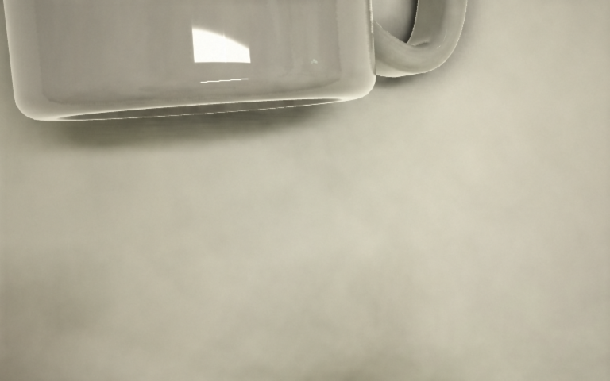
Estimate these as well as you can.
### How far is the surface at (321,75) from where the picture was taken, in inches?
Its depth is about 5.1 in.

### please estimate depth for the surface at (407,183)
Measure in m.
0.208 m from the camera.

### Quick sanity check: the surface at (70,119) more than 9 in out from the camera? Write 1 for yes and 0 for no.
0

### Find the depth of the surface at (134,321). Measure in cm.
The depth is 20.7 cm.

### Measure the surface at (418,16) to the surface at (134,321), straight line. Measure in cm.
Around 12.4 cm, point to point.

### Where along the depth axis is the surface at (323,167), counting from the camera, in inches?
Roughly 8.1 in.

